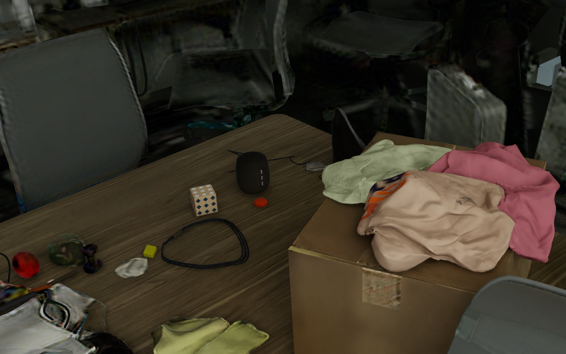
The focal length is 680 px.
the pink clothes at (525, 191) vs the coiled black cable at (215, 265), which is further away I'd go with the coiled black cable.
Give me the depth of the peach clothes at (483, 235). 1.1 metres or so.
What's the z-distance of pixel (255, 222) from the camera? Depth: 1.7 metres.
